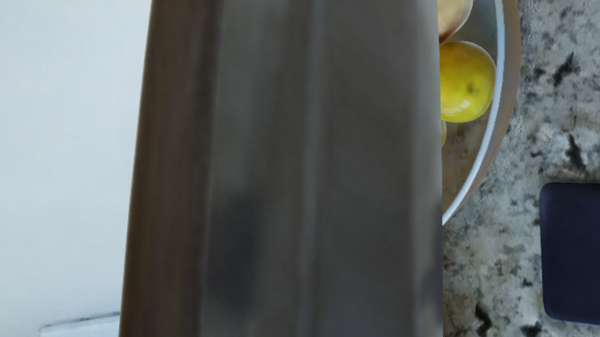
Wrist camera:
In terms of distance to the camera, which is greater: the spot at pixel column 12, row 278 or the spot at pixel column 292, row 335? Return JSON.
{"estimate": "spot at pixel column 12, row 278"}
Does the gap between the lens and the spot at pixel column 316, row 199 exceed 10 centimetres? Return JSON.
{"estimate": false}
Estimate the real-world distance between the spot at pixel column 386, row 94 and the spot at pixel column 316, row 199. (in cm) Return JSON.
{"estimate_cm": 1.7}
Report the point-to-point distance between the spot at pixel column 292, row 335 and the spot at pixel column 105, row 59. (in cm) Return JSON.
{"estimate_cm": 66.1}
I'd like the distance from the camera to the spot at pixel column 324, row 286. (in cm) Return JSON.
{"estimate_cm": 7.5}
